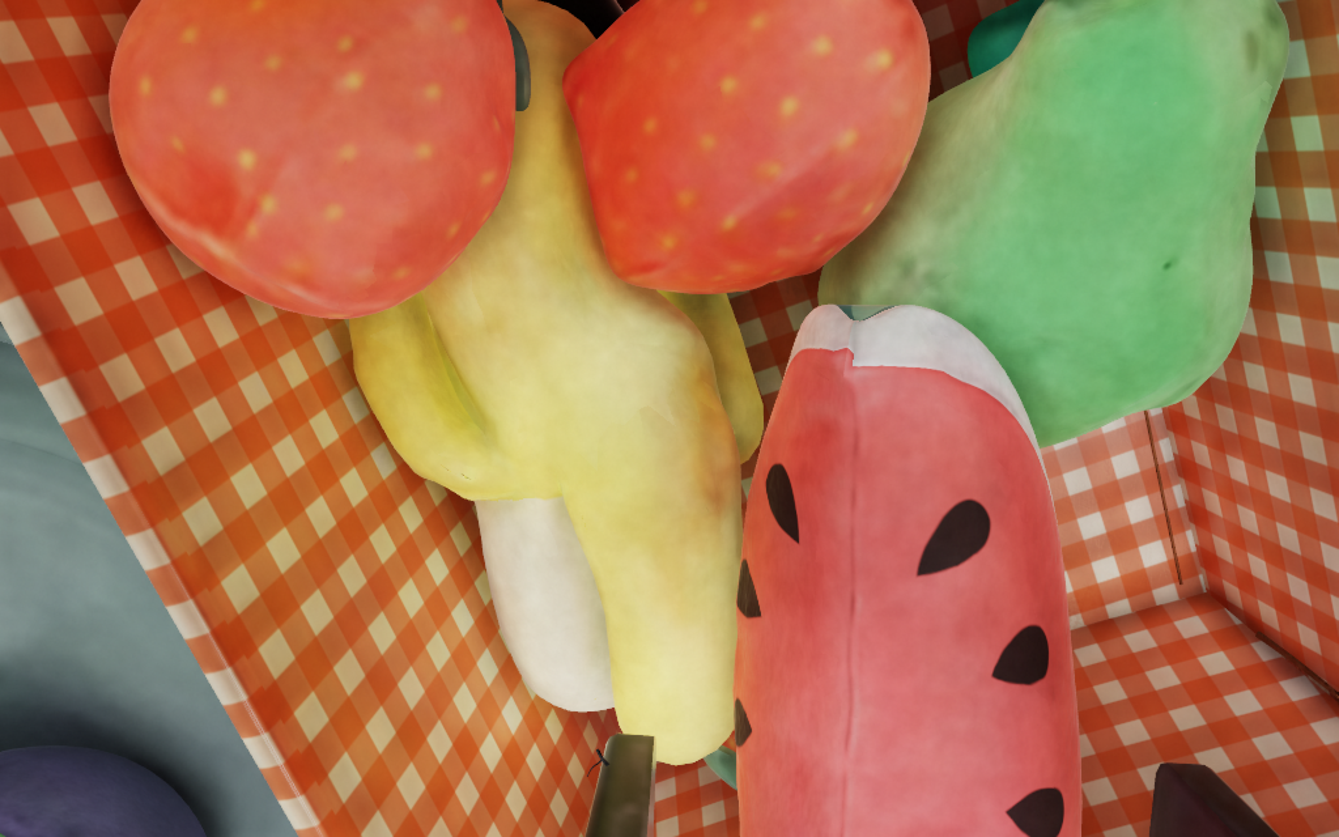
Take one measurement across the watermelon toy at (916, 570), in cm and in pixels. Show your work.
Actual size ≈ 4.7 cm
Opposite edges: (740, 570), (1064, 570)
Size in pixels = 1064 - 740 = 324 px
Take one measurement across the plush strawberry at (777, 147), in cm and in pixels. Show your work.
Actual size ≈ 4.8 cm
Opposite edges: (580, 147), (915, 147)
Size in pixels = 915 - 580 = 335 px
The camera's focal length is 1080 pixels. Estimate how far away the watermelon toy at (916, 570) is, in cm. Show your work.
Depth = focal length × actual size / size in pixels = 1080 × 4.7 / 324 = 15.7 cm
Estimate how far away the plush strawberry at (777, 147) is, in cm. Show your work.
Depth = focal length × actual size / size in pixels = 1080 × 4.8 / 335 = 15.5 cm
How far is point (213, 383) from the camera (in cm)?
15.2
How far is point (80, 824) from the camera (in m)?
0.222
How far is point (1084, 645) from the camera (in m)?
0.227
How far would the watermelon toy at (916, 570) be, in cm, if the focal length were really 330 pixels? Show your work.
Depth = focal length × actual size / size in pixels = 330 × 4.7 / 324 = 4.8 cm
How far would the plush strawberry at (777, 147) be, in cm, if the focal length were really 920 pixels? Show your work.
Depth = focal length × actual size / size in pixels = 920 × 4.8 / 335 = 13.2 cm
